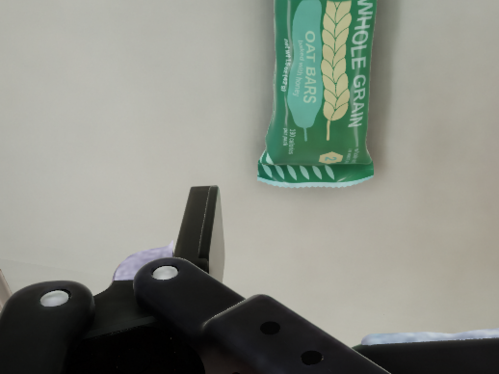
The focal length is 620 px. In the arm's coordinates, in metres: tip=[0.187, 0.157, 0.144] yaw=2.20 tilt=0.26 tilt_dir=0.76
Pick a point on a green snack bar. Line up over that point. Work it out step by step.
Green snack bar: at (313, 30)
Going straight down, the gripper lands at: (329, 38)
Gap right in the image ≈ -0.006 m
Gap up in the image ≈ 0.003 m
Image right, in the arm's axes = (cos(yaw), sin(yaw)) = (cos(2.20), sin(2.20)) = (-0.589, 0.808)
Image up, in the arm's axes = (-sin(yaw), cos(yaw)) = (-0.808, -0.589)
Move = gap right × image right + gap up × image up = -0.006 × (-0.589, 0.808) + 0.003 × (-0.808, -0.589) = (0.001, -0.007) m
New position = tip + move = (0.187, 0.157) + (0.001, -0.007) = (0.188, 0.150) m
Length of the move = √(0.001² + (-0.007)²) = 0.007 m
Lined up before moving (within 0.02 m)? 0.007 < 0.02, so yes
